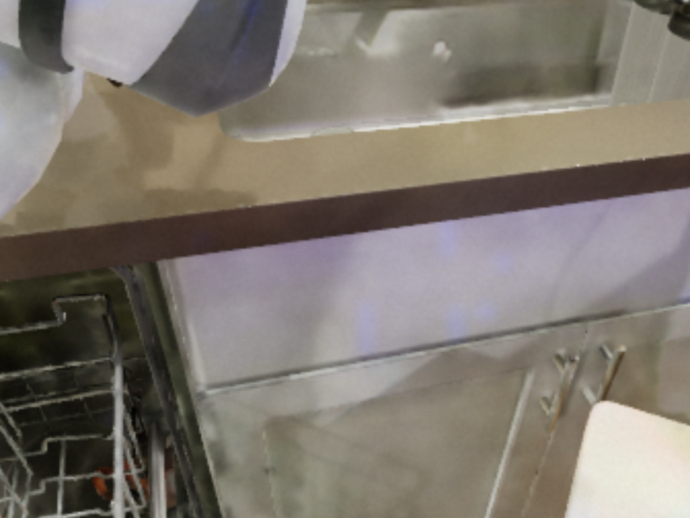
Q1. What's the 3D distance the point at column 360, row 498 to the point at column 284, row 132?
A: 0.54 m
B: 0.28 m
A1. A

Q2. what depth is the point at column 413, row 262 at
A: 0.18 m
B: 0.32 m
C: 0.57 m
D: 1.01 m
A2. C

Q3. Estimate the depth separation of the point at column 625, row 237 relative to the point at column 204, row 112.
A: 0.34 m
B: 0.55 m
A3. A

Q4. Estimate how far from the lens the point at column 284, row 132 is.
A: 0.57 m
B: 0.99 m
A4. B

